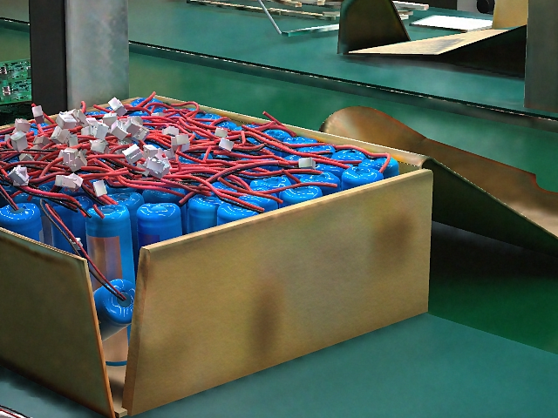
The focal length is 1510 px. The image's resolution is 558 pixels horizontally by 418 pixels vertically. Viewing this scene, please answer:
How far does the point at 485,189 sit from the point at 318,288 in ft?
0.929

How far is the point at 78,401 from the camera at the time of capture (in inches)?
23.55

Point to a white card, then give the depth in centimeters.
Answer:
[468,25], 156.7 centimeters

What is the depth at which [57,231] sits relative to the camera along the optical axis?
0.626 metres

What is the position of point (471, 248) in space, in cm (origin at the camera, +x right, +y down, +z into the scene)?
(10.4, 2.2, 82.0)

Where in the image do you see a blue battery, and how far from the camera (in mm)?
(112, 313), 575 mm

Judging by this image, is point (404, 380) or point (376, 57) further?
point (376, 57)

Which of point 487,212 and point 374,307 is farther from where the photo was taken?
point 487,212

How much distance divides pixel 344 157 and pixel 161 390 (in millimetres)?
149

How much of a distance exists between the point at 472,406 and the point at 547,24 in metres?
0.579

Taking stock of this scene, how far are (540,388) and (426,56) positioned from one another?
0.786 m

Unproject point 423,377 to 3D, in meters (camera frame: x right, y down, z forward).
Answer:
(0.058, 0.068, 0.611)

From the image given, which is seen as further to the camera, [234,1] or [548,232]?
[234,1]

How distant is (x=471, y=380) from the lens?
60.6 centimetres

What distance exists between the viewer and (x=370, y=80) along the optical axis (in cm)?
124.7

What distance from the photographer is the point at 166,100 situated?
0.805 meters

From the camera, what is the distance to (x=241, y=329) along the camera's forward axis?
0.608m

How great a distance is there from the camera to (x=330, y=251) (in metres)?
0.628

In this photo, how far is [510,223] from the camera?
747 millimetres
